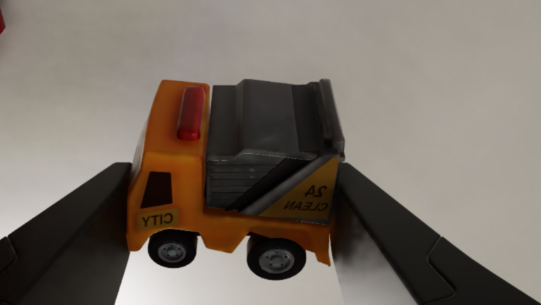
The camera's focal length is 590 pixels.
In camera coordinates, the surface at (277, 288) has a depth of 273 millimeters.
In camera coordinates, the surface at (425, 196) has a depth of 239 millimeters.
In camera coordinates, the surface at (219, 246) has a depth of 118 millimeters.
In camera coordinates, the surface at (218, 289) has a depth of 272 millimeters.
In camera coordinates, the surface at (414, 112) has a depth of 213 millimeters.
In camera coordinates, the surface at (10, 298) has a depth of 73 millimeters.
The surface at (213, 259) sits 259 millimeters from the camera.
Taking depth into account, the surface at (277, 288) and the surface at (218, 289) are 27 millimeters apart.
